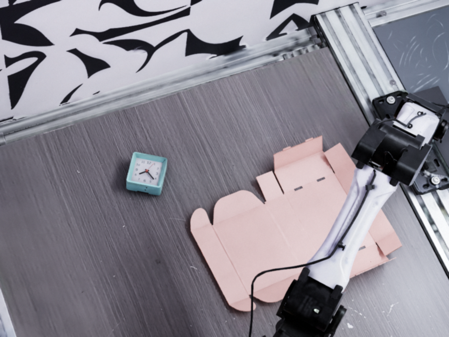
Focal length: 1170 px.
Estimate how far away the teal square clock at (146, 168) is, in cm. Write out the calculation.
Actual size: about 6.7 cm
Endpoints: (142, 193), (150, 154)
Size in the image = sqrt((150 - 142)^2 + (193 - 154)^2) = 40 px
Depth = focal length * actual size / size in the image = 1170 * 6.7 / 40 = 196.0 cm
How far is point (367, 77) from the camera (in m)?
2.149
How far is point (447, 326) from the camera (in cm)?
192.6
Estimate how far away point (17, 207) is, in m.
1.971
